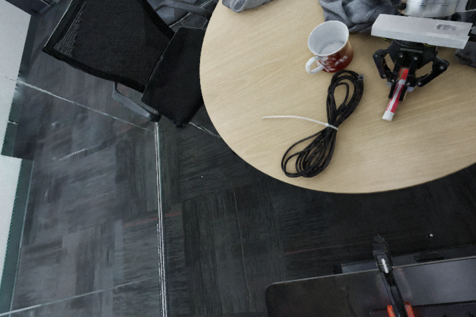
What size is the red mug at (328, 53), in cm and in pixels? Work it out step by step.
Physical size ≈ 12.5 cm
Edges: (326, 21), (330, 72)
Size in the image = √((330 − 326)² + (72 − 21)²) = 51 px
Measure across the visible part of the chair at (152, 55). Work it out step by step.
Physical size ≈ 57.9 cm
Edges: (128, 109), (179, 0)
Size in the image = √((179 − 128)² + (109 − 0)²) = 120 px
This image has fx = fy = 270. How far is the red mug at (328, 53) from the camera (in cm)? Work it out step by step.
Distance from the camera = focal length × physical size ÷ size in the image = 270 × 12.5 ÷ 51 = 66.2 cm
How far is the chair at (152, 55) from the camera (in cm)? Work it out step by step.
Distance from the camera = focal length × physical size ÷ size in the image = 270 × 57.9 ÷ 120 = 130.3 cm
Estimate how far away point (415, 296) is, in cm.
35.5
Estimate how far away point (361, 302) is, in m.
0.381
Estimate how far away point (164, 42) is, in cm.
152.0
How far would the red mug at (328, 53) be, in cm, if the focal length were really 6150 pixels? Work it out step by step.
Distance from the camera = focal length × physical size ÷ size in the image = 6150 × 12.5 ÷ 51 = 1507.4 cm
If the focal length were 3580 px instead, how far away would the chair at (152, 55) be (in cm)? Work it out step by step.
Distance from the camera = focal length × physical size ÷ size in the image = 3580 × 57.9 ÷ 120 = 1727.3 cm
